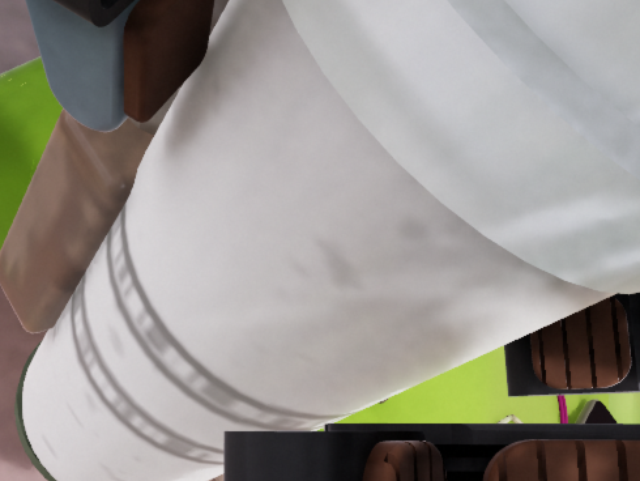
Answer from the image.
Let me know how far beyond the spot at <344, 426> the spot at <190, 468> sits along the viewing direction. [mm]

70 millimetres

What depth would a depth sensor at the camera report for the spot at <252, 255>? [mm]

91 millimetres

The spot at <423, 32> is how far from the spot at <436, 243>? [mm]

24 millimetres

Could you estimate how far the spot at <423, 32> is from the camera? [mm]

66 millimetres

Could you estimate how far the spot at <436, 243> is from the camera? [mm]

78 millimetres

